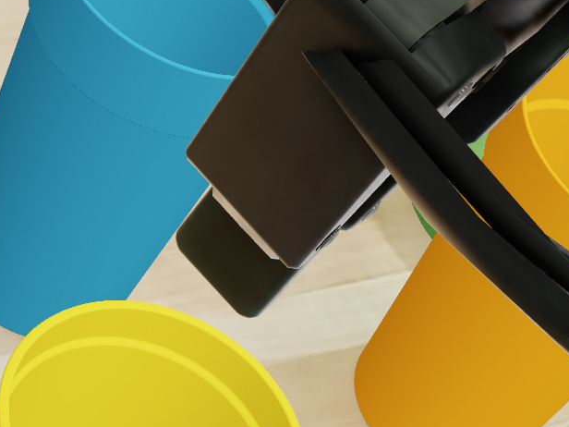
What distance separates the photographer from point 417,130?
29.0 cm

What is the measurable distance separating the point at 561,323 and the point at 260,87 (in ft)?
0.265

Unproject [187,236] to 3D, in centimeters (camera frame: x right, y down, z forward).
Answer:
(-1.8, 0.4, 39.2)

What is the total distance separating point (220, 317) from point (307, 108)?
1.509 feet

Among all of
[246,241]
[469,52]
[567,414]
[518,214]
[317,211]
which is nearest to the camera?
[518,214]

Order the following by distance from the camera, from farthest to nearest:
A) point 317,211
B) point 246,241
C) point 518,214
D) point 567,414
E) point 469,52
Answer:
point 567,414 → point 246,241 → point 317,211 → point 469,52 → point 518,214

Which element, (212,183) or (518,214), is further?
(212,183)

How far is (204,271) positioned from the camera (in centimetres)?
39.3

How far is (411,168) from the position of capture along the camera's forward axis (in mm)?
285

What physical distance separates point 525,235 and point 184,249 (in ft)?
0.437

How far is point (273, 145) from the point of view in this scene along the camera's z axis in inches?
12.87

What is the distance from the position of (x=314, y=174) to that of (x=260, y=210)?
0.057 ft

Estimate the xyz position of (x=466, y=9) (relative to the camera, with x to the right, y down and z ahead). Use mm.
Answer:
(27, -30, 314)

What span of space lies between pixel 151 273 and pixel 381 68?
0.479m

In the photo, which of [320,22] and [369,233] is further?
[369,233]

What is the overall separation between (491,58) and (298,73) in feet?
0.093

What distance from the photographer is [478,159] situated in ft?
0.925

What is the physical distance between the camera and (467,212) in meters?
0.275

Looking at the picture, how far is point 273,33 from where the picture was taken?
0.312 m

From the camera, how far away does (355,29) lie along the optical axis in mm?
301

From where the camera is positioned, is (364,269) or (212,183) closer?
(212,183)

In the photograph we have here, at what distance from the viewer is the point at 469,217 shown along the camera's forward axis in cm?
27.4

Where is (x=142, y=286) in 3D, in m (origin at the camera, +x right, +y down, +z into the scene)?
(-0.051, 0.026, 0.766)
